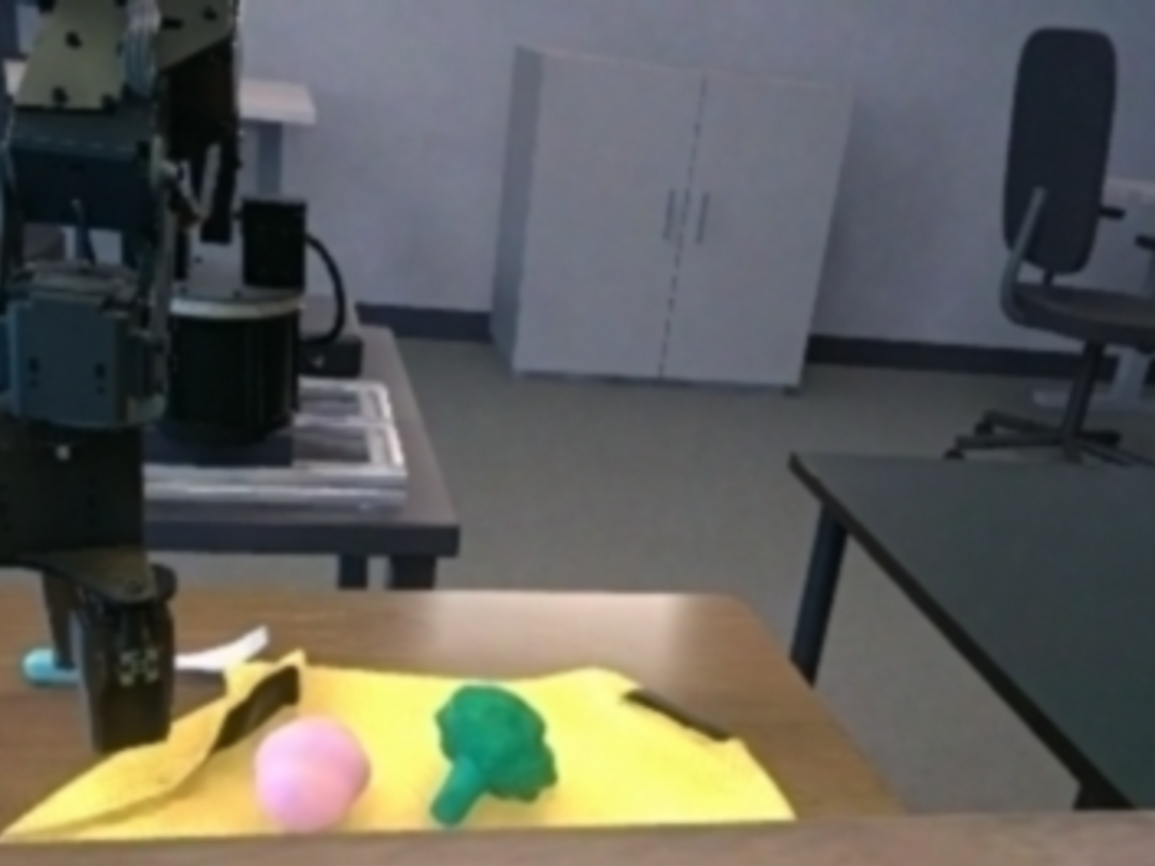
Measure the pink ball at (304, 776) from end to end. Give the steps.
Actual size ~ 4.1 cm
Edges: (269, 813), (350, 731)
Size in the image = sqrt((350 - 269)**2 + (813 - 731)**2) = 115 px
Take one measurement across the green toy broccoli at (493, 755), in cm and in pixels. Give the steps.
Actual size ~ 4.4 cm
Edges: (493, 686), (493, 797)
Size in the image = 797 - 686 = 111 px
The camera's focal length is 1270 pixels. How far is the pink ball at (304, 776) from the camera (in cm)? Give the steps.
Distance from the camera = focal length * actual size / size in the image = 1270 * 4.1 / 115 = 45.3 cm
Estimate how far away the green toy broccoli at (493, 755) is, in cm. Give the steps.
Distance from the camera = focal length * actual size / size in the image = 1270 * 4.4 / 111 = 50.3 cm
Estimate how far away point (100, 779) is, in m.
0.477
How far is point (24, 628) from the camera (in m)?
0.593
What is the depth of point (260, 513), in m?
0.731
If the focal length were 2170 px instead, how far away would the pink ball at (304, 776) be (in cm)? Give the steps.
Distance from the camera = focal length * actual size / size in the image = 2170 * 4.1 / 115 = 77.4 cm
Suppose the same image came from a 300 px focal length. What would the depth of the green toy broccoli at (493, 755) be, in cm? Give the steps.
Distance from the camera = focal length * actual size / size in the image = 300 * 4.4 / 111 = 11.9 cm
